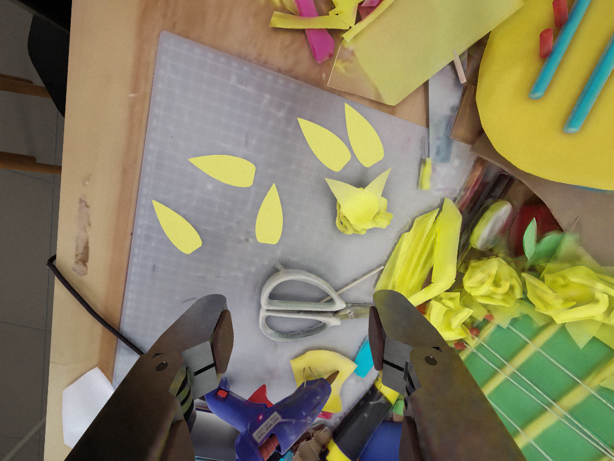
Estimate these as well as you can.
**Question:** How much distance separates the camera from the small yellow foam flower at (367, 201)? Use mm.
**Answer:** 206

**Question:** From where this photo was taken, how far away is the grey-blue flat strip at (439, 107)? Use mm.
**Answer:** 213

**Question:** does the camera sit more than 86 millimetres from the yellow foam offcuts at (277, 20)
**Answer:** yes

**Question:** What's the 3D distance the grey-blue flat strip at (439, 107) to the blue hot glue gun at (256, 418)? Use mm.
**Answer:** 334

**Question:** Determine whether the white scissors at (297, 308) is positioned at a distance of less than 100 millimetres from the camera.
**Answer:** no

**Question:** I'm trying to tell which is farther from the camera, the spot at (280, 96) or the spot at (514, 185).
**Answer:** spot at (514, 185)

**Question:** how far between the yellow foam offcuts at (277, 20) and the small yellow foam flower at (367, 201)
Use mm.
**Answer:** 160

**Question:** What's the distance from my viewpoint to the spot at (237, 117)? Use mm.
**Answer:** 208

